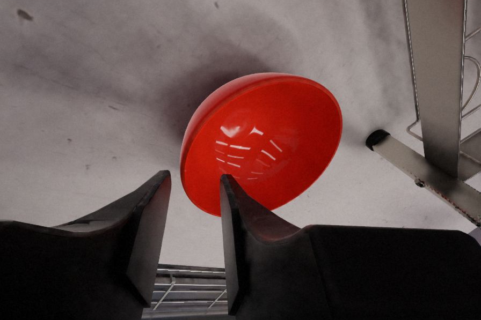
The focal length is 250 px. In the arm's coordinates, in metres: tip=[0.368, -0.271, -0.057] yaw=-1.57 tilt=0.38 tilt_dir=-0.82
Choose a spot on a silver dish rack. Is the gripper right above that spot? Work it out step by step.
Silver dish rack: pixel (429, 15)
Where the gripper would land: (187, 151)
Error right in the picture ≈ 0.126 m
Error up in the picture ≈ 0.072 m
Picture right, in the arm's axes = (cos(yaw), sin(yaw)) = (cos(-1.57), sin(-1.57)) = (0.001, -1.000)
Picture up, in the arm's axes = (-sin(yaw), cos(yaw)) = (1.000, 0.001)
Move = error right · picture right + error up · picture up = 0.126 · (0.001, -1.000) + 0.072 · (1.000, 0.001) = (0.072, -0.126) m
New position = tip + move = (0.368, -0.271) + (0.072, -0.126) = (0.440, -0.397) m
Distance to move = √(0.072² + (-0.126)²) = 0.145 m
Lined up (within 0.02 m)? 0.145 ≥ 0.02, so no
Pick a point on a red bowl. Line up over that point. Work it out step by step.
Red bowl: pixel (273, 123)
Where the gripper would land: (187, 151)
Error right in the picture ≈ 0.079 m
Error up in the picture ≈ -0.011 m, ignoring height (the point only appears above the landing spot because of the viewpoint)
Picture right, in the arm's axes = (cos(yaw), sin(yaw)) = (cos(-1.57), sin(-1.57)) = (0.001, -1.000)
Picture up, in the arm's axes = (-sin(yaw), cos(yaw)) = (1.000, 0.001)
Move = error right · picture right + error up · picture up = 0.079 · (0.001, -1.000) + (-0.011) · (1.000, 0.001) = (-0.011, -0.079) m
New position = tip + move = (0.368, -0.271) + (-0.011, -0.079) = (0.357, -0.350) m
Distance to move = √((-0.011)² + (-0.079)²) = 0.080 m
Lined up to begin with (within 0.02 m)? 0.080 ≥ 0.02, so no
